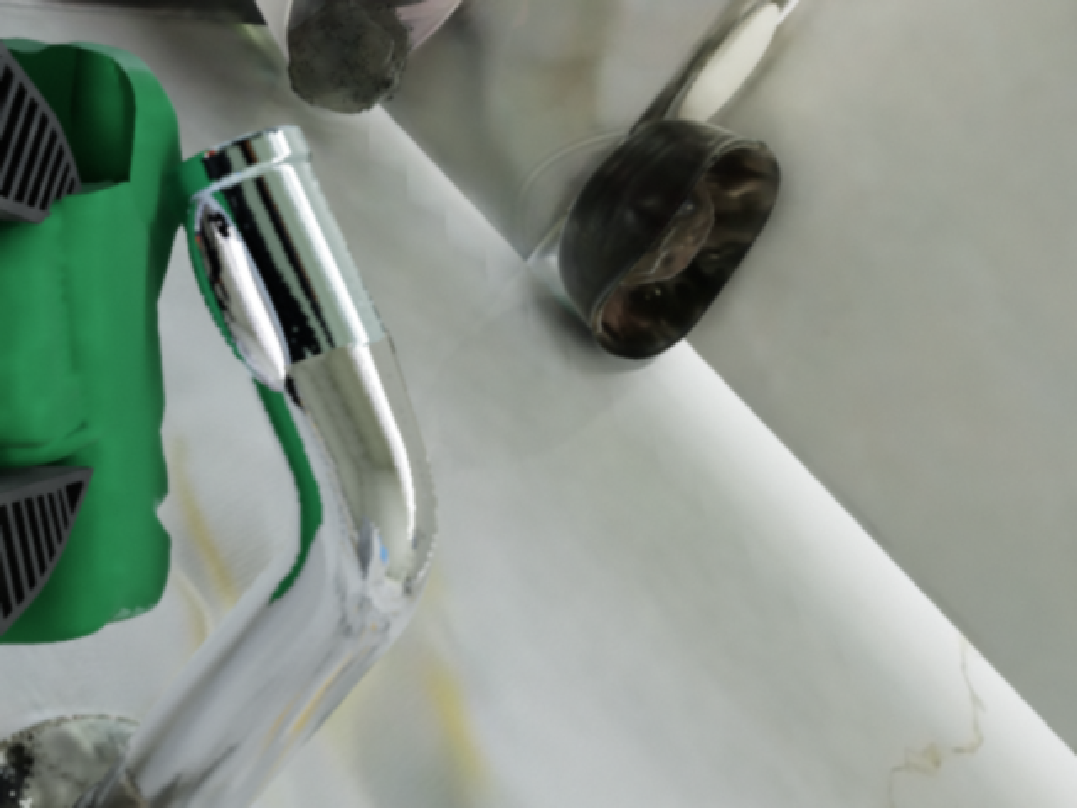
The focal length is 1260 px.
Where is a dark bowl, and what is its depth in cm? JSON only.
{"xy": [690, 231], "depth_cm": 55.2}
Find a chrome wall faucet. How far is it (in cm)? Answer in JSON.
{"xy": [339, 473], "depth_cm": 20.0}
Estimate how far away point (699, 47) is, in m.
0.523
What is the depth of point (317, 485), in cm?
20.2
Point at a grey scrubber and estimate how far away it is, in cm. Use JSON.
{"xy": [327, 54], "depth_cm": 48.7}
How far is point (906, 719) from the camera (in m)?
0.500
